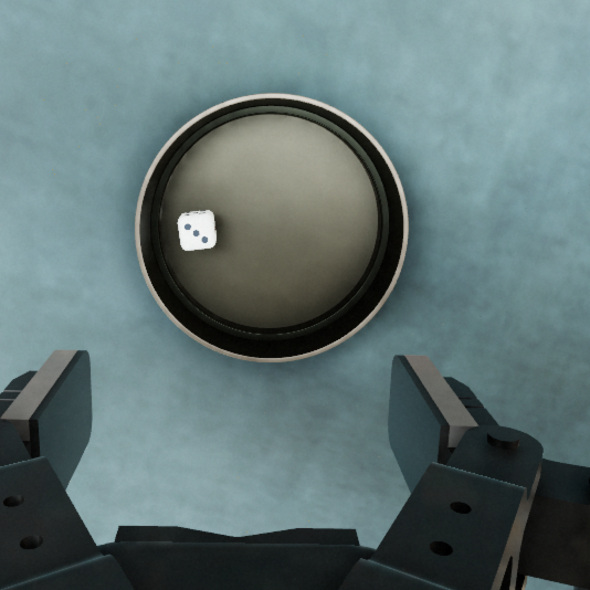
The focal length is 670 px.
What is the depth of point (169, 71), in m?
0.211
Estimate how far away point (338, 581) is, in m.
0.077
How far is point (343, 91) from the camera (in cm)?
21.3
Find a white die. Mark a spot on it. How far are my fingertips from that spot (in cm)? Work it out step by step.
Where the fingertips would meet: at (240, 392), depth ~ 15.4 cm
White die: at (199, 229), depth ~ 20.7 cm
Forward = object depth - fingertip depth = 20.7 - 15.4 = 5.3 cm
Right of the fingertips ~ -1.3 cm
Down from the fingertips ~ -4.0 cm
Distance = sqrt(forward**2 + right**2 + down**2) = sqrt(5.3**2 + (-1.3)**2 + (-4.0)**2) = 6.8 cm
